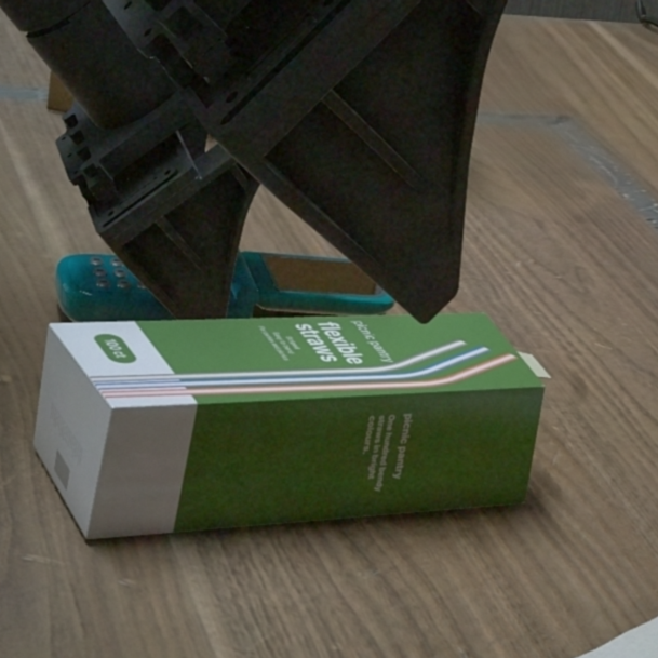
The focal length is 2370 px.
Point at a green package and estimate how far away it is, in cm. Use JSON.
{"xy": [350, 452], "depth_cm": 93.3}
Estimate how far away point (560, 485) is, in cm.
100.9
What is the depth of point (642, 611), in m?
0.92
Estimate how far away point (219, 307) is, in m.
1.06
